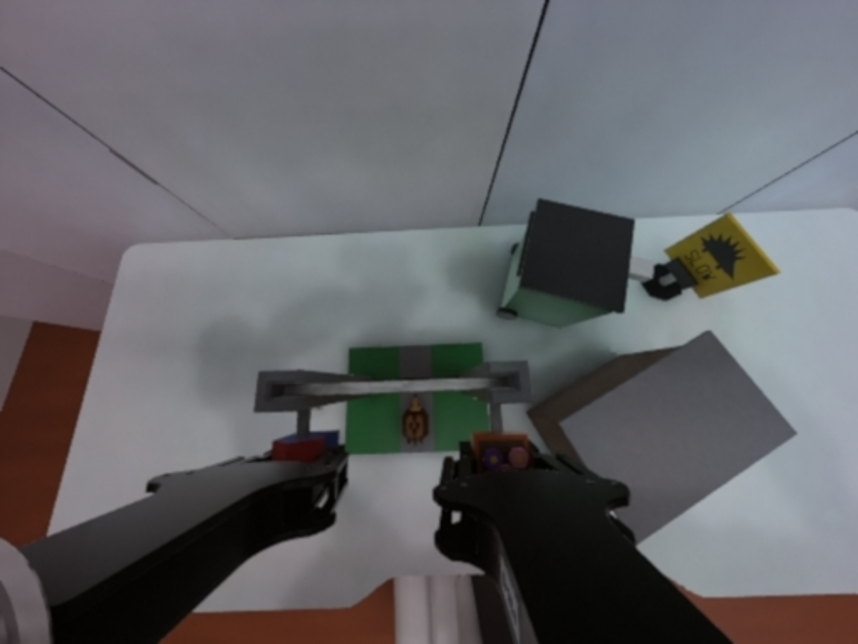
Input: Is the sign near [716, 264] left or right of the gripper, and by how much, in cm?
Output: Estimate: 29.8 centimeters right.
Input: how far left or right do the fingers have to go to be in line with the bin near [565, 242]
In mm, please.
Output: Close to 97 millimeters right.
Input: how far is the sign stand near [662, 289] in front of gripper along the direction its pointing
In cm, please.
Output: Something like 17.8 centimeters.
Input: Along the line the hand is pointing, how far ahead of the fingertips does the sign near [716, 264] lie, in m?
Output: 0.109 meters from the fingertips.
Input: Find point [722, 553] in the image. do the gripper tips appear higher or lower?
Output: The gripper tips are higher in the image.
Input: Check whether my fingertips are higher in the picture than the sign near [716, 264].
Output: Nope.
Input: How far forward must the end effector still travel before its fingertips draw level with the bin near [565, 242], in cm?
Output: Something like 6.8 centimeters.
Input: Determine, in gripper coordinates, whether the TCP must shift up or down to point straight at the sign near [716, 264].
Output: Move the gripper up.
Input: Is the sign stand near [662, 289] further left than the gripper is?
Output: Nope.
